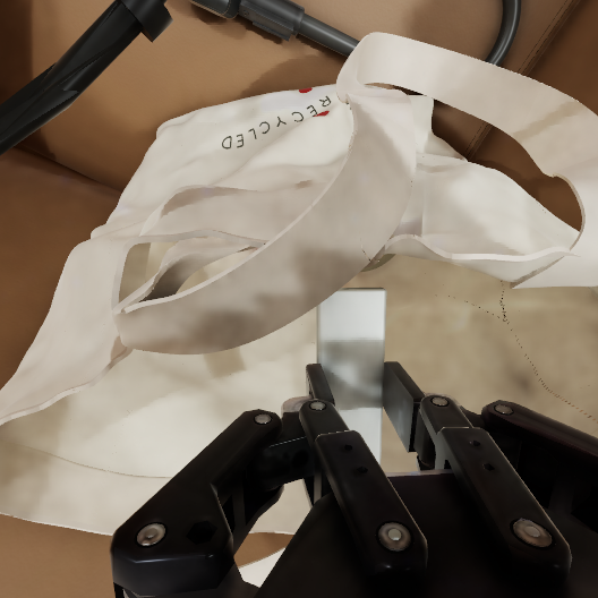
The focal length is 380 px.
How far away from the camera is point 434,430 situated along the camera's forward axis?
0.110m

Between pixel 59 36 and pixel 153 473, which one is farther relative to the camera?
pixel 59 36

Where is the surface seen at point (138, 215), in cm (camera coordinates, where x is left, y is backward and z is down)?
(12.8, -30.2, -6.6)

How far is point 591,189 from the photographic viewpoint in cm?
12.9

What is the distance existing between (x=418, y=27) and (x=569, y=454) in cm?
38.4

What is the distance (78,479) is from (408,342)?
253mm

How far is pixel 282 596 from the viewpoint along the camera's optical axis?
0.063m

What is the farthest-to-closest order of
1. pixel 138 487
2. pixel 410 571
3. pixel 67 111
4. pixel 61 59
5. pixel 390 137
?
pixel 67 111, pixel 138 487, pixel 390 137, pixel 61 59, pixel 410 571

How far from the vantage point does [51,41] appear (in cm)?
34.4

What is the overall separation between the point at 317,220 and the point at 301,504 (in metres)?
0.163

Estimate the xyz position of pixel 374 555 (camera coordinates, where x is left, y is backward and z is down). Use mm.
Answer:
(-13, -63, 44)

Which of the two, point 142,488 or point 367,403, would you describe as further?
point 142,488

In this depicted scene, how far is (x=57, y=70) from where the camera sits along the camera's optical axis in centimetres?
8.4

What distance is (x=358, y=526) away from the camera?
0.070m

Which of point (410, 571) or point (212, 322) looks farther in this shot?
point (212, 322)

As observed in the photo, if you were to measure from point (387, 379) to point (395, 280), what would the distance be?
319 millimetres

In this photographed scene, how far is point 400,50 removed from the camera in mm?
291

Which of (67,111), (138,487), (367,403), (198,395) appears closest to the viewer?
(367,403)

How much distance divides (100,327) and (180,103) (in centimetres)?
28.9

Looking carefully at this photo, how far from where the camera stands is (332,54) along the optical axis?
0.355 metres

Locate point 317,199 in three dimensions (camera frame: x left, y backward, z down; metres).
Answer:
(-0.005, -0.094, -0.024)

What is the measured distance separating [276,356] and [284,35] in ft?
0.890

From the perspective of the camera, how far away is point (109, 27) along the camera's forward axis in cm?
8.2
